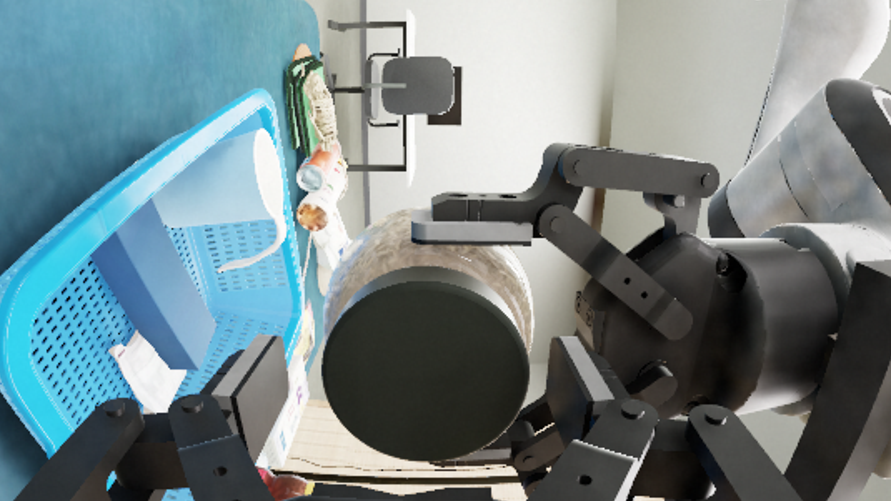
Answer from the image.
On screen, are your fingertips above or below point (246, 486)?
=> The fingertips appear above point (246, 486) in the 2D image.
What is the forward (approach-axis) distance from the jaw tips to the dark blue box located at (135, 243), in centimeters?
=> Something like 15.7 cm.
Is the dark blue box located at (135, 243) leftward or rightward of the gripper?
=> Left, judging by the image.
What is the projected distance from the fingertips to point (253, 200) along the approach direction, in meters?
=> I'd say 0.234 m.
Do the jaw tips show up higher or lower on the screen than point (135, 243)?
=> The jaw tips are lower in the image.
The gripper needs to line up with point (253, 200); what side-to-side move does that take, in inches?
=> It comes to 5.5 in to the left.
